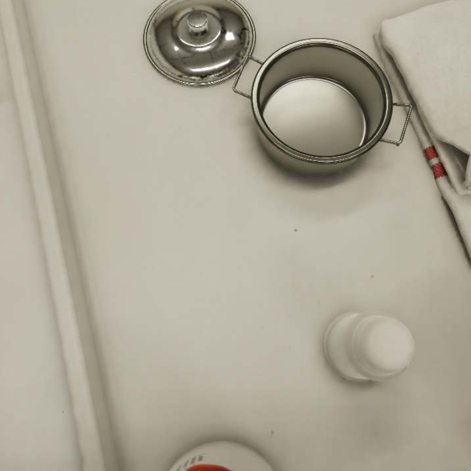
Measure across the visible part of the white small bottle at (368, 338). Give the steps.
Physical span ≈ 3.9 cm
Edge pixels: (368, 310), (368, 379)
Span in the image = 379 - 310 = 69 px
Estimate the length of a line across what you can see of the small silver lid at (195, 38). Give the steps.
Physical span ≈ 9.3 cm
Edge pixels: (143, 38), (255, 38)
Span in the image = 255 - 143 = 112 px
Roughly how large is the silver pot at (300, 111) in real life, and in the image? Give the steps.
Physical span ≈ 10.0 cm
Edge pixels: (257, 127), (385, 75)
Span in the image = √((385 - 257)² + (127 - 75)²) = 138 px
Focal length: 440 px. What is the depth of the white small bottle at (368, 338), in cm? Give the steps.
Distance from the camera = focal length · physical span / span in the image = 440 · 3.9 / 69 = 24.9 cm
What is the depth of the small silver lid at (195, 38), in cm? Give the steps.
Distance from the camera = focal length · physical span / span in the image = 440 · 9.3 / 112 = 36.5 cm
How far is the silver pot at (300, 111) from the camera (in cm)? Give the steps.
Distance from the camera = focal length · physical span / span in the image = 440 · 10.0 / 138 = 31.9 cm
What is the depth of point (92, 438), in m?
0.27
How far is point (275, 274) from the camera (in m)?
0.32
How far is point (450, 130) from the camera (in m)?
0.32
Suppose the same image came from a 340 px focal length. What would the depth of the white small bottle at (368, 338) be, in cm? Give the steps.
Distance from the camera = focal length · physical span / span in the image = 340 · 3.9 / 69 = 19.2 cm
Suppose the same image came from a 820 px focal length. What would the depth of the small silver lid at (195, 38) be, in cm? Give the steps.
Distance from the camera = focal length · physical span / span in the image = 820 · 9.3 / 112 = 68.1 cm
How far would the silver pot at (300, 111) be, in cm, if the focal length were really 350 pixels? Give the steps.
Distance from the camera = focal length · physical span / span in the image = 350 · 10.0 / 138 = 25.4 cm
